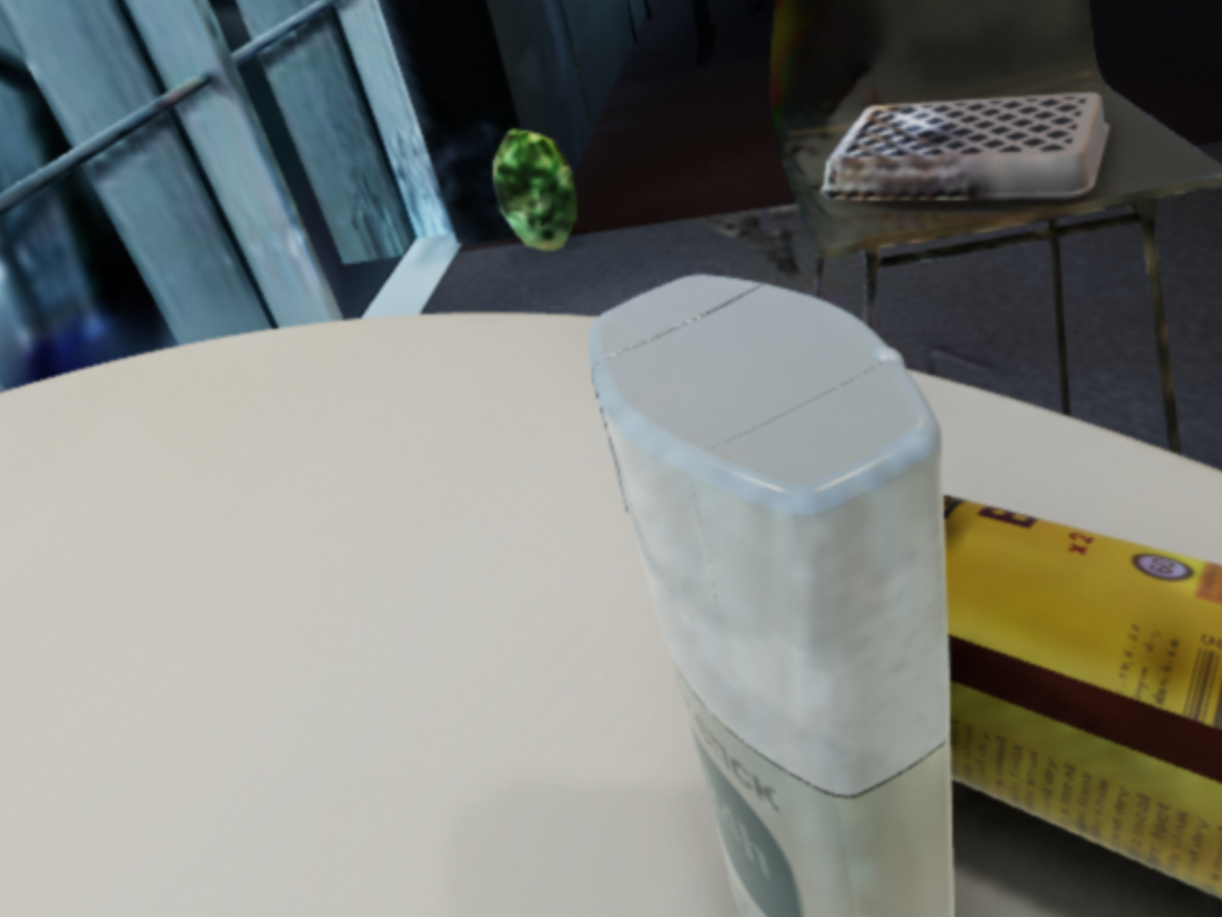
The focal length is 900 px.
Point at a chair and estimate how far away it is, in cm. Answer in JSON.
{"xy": [1014, 1], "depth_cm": 121.6}
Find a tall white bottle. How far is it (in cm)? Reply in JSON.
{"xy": [875, 878], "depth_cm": 11.2}
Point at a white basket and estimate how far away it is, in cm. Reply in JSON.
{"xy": [1020, 131], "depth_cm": 104.9}
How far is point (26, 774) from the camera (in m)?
0.23
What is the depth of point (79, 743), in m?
0.24
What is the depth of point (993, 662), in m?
0.14
